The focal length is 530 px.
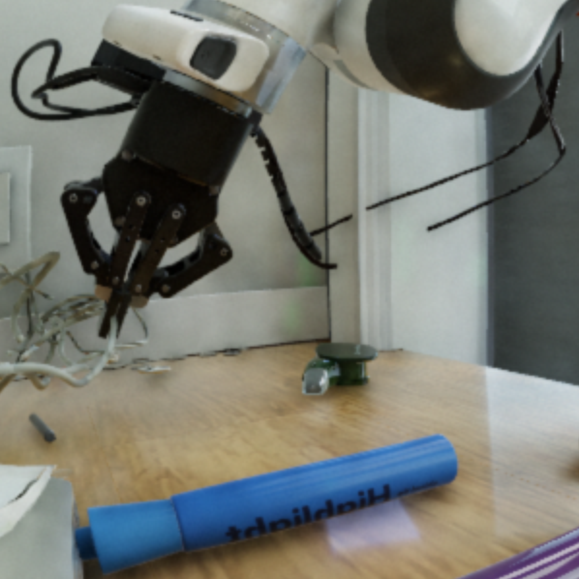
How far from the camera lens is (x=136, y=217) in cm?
33.7

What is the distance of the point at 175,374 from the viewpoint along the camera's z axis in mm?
424

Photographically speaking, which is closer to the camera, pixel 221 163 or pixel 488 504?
pixel 488 504

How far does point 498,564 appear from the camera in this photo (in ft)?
0.281

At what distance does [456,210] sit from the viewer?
50.1 centimetres

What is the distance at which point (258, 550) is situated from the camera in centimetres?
13.5

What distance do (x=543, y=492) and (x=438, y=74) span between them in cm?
20.9

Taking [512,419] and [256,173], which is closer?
[512,419]

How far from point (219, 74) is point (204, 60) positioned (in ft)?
0.054

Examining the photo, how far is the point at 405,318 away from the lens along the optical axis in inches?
18.95

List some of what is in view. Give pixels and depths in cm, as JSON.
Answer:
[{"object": "blue marker", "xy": [366, 477], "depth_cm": 14.9}]

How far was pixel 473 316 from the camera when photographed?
20.18 inches

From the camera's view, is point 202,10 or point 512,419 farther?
point 202,10

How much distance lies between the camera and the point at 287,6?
0.949ft

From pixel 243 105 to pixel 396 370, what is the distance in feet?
0.707

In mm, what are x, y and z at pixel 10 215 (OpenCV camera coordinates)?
(-262, -76, 454)

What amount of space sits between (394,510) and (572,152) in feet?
1.500

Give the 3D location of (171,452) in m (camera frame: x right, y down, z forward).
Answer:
(-0.055, 0.070, 0.228)
